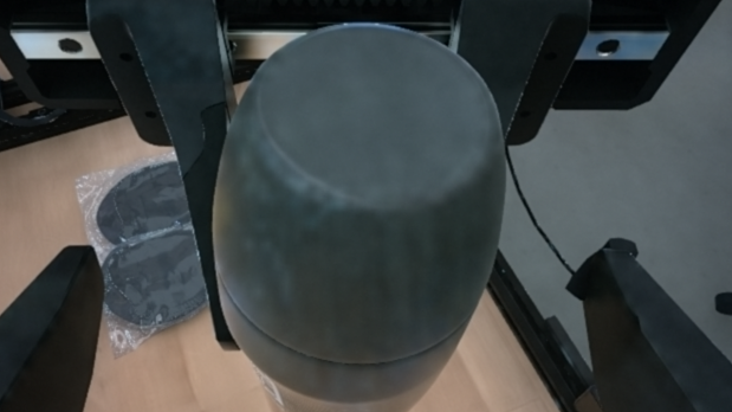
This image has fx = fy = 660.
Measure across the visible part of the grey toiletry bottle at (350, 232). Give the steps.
True size ≈ 3.8 cm
Edges: (212, 209), (495, 256)
Size in pixels = √((495 - 212)² + (256 - 209)²) = 287 px
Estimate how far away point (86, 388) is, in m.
0.10
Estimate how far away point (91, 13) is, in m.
0.14
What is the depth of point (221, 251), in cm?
9.3
